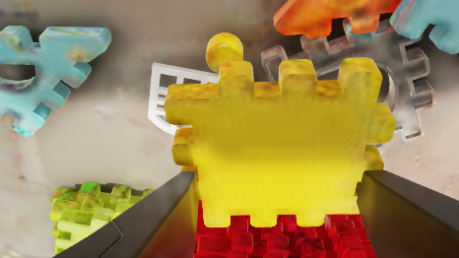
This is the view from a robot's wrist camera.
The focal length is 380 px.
To aim at the blue triangular tile at (72,55), where should the TCP go, across and up or down? Answer: Left 6.3 centimetres, up 3.3 centimetres.
How far are the pincers' tips from the orange triangular tile at (324,7)? Answer: 5.4 centimetres.
In the direction the gripper is pointing, how far off is the blue triangular tile at (72,55)? Answer: 2.4 centimetres.
